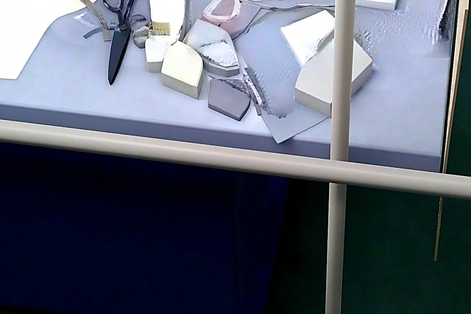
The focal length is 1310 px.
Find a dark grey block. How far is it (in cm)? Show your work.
Position in the image: (226, 96)
Edges: (208, 96), (250, 101)
Apparent span = sqrt((250 - 208)^2 + (101 - 96)^2) = 42 px
Actual span ≈ 6.7 cm
Distance from the camera = focal length * actual span / apparent span = 1310 * 6.7 / 42 = 209.0 cm
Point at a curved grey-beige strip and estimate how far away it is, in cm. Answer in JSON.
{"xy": [98, 16], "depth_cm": 221.8}
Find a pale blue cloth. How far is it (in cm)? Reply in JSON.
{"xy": [272, 71], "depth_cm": 212.6}
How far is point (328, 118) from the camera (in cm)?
206.1
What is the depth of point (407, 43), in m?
2.165
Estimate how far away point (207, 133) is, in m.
2.065
